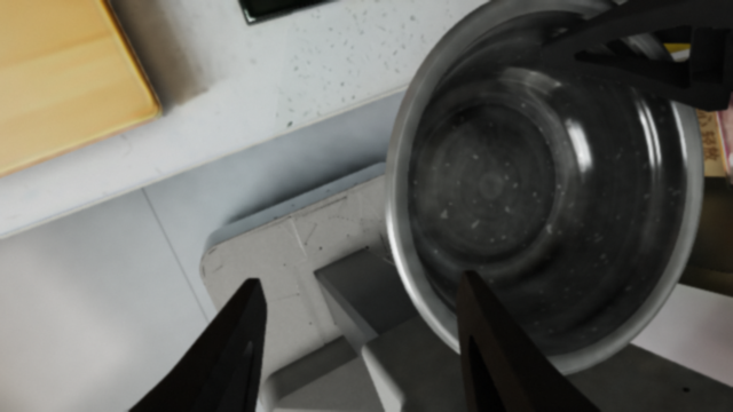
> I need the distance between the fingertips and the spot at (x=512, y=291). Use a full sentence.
The spot at (x=512, y=291) sits 16.6 centimetres from the gripper's fingertips.
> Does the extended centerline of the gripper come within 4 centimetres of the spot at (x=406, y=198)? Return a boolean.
True
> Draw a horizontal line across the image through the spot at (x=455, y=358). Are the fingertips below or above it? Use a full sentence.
The fingertips appear above the spot at (x=455, y=358) in the image.
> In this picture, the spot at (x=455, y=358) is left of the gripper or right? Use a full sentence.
From the hand's current position, the spot at (x=455, y=358) is to the right.
